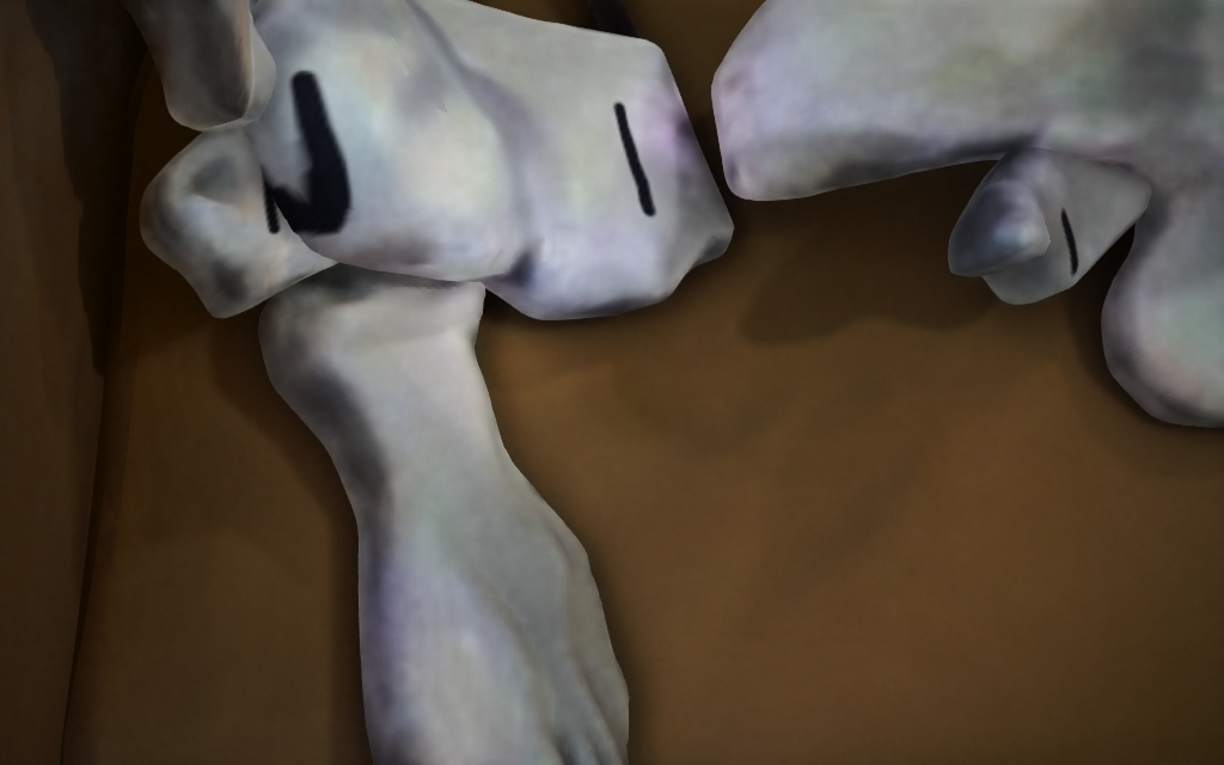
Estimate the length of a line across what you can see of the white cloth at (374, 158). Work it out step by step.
Actual size ~ 14.0 cm
Endpoints: (173, 157), (706, 161)
Size in the image = sqrt((706 - 173)**2 + (161 - 157)**2) = 533 px
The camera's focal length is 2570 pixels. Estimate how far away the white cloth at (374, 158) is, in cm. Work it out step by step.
Distance from the camera = focal length * actual size / size in the image = 2570 * 14.0 / 533 = 67.5 cm
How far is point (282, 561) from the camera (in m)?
0.68
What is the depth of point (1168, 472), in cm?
68.0
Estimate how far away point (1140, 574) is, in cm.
67.5
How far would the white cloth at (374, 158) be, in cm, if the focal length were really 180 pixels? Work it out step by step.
Distance from the camera = focal length * actual size / size in the image = 180 * 14.0 / 533 = 4.7 cm
